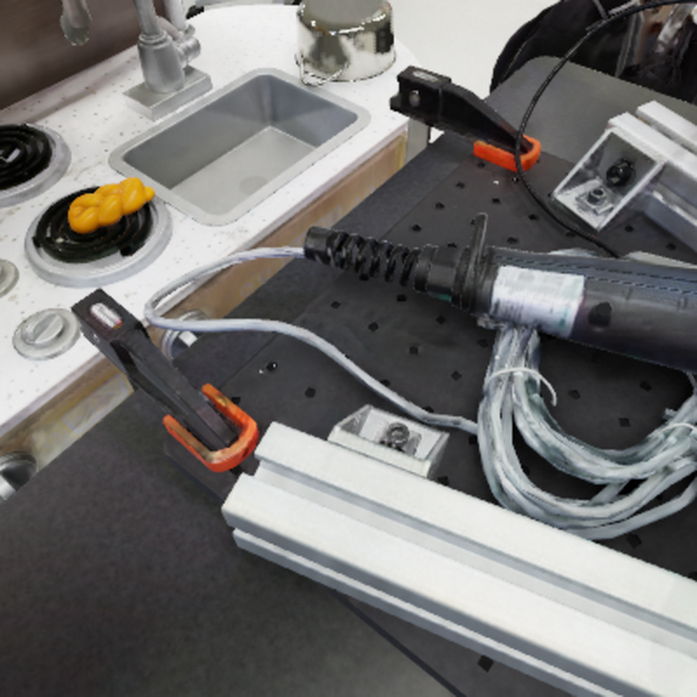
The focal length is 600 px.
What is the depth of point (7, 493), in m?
0.462
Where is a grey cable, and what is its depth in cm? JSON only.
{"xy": [570, 455], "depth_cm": 23.8}
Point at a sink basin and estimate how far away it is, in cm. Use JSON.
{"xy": [227, 162], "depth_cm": 75.2}
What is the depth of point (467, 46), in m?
1.922
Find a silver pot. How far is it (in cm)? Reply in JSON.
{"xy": [342, 39], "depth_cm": 70.0}
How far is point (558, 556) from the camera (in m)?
0.203
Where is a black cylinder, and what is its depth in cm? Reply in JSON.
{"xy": [629, 311], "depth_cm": 26.0}
